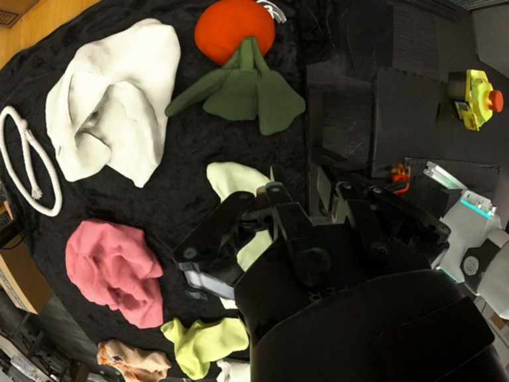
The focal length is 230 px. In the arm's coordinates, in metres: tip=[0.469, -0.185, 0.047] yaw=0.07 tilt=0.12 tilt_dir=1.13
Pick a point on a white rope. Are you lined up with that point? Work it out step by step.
White rope: at (21, 127)
Where the gripper would land: (274, 149)
Error right in the image ≈ -0.405 m
Error up in the image ≈ 0.088 m
Image right, in the arm's axes = (cos(yaw), sin(yaw)) = (cos(0.07), sin(0.07)) = (0.998, 0.070)
Image up, in the arm's axes = (-sin(yaw), cos(yaw)) = (-0.070, 0.998)
Move = error right × image right + error up × image up = -0.405 × (0.998, 0.070) + 0.088 × (-0.070, 0.998) = (-0.410, 0.059) m
Target = tip + move = (0.469, -0.185) + (-0.410, 0.059) = (0.059, -0.126) m
Distance to move = √((-0.410)² + 0.059²) = 0.414 m
Lined up (within 0.02 m)? 0.414 ≥ 0.02, so no
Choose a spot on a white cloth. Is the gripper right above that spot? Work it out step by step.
White cloth: at (101, 109)
Where the gripper would land: (274, 149)
Error right in the image ≈ -0.218 m
Error up in the image ≈ 0.074 m
Image right, in the arm's axes = (cos(yaw), sin(yaw)) = (cos(0.07), sin(0.07)) = (0.998, 0.070)
Image up, in the arm's axes = (-sin(yaw), cos(yaw)) = (-0.070, 0.998)
Move = error right × image right + error up × image up = -0.218 × (0.998, 0.070) + 0.074 × (-0.070, 0.998) = (-0.223, 0.059) m
Target = tip + move = (0.469, -0.185) + (-0.223, 0.059) = (0.246, -0.126) m
Distance to move = √((-0.223)² + 0.059²) = 0.231 m
Lined up (within 0.02 m)? 0.231 ≥ 0.02, so no
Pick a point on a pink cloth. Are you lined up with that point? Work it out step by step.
Pink cloth: at (122, 273)
Where the gripper would land: (274, 149)
Error right in the image ≈ -0.238 m
Error up in the image ≈ -0.161 m
Image right, in the arm's axes = (cos(yaw), sin(yaw)) = (cos(0.07), sin(0.07)) = (0.998, 0.070)
Image up, in the arm's axes = (-sin(yaw), cos(yaw)) = (-0.070, 0.998)
Move = error right × image right + error up × image up = -0.238 × (0.998, 0.070) + (-0.161) × (-0.070, 0.998) = (-0.226, -0.177) m
Target = tip + move = (0.469, -0.185) + (-0.226, -0.177) = (0.243, -0.362) m
Distance to move = √((-0.226)² + (-0.177)²) = 0.287 m
Lined up (within 0.02 m)? 0.287 ≥ 0.02, so no
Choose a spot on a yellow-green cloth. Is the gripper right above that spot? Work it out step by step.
Yellow-green cloth: at (217, 339)
Where the gripper would land: (274, 149)
Error right in the image ≈ -0.112 m
Error up in the image ≈ -0.336 m
Image right, in the arm's axes = (cos(yaw), sin(yaw)) = (cos(0.07), sin(0.07)) = (0.998, 0.070)
Image up, in the arm's axes = (-sin(yaw), cos(yaw)) = (-0.070, 0.998)
Move = error right × image right + error up × image up = -0.112 × (0.998, 0.070) + (-0.336) × (-0.070, 0.998) = (-0.088, -0.343) m
Target = tip + move = (0.469, -0.185) + (-0.088, -0.343) = (0.381, -0.528) m
Distance to move = √((-0.088)² + (-0.343)²) = 0.354 m
Lined up (within 0.02 m)? 0.354 ≥ 0.02, so no
